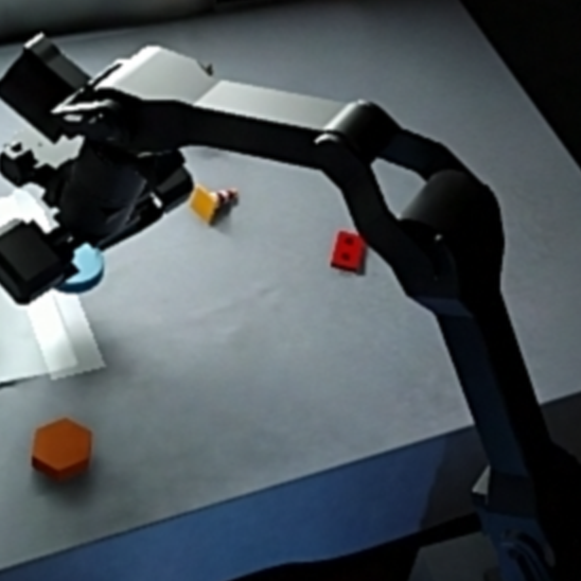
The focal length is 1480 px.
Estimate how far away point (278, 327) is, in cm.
133.8
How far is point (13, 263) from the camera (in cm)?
114.6
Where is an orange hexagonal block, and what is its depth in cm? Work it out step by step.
Position in the image: (56, 444)
Endpoints: (61, 417), (61, 479)
Span in the image = 479 − 417 = 62 px
True span ≈ 5.1 cm
Depth = focal length × true span / span in the image = 1480 × 5.1 / 62 = 121.7 cm
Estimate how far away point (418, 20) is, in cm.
170.1
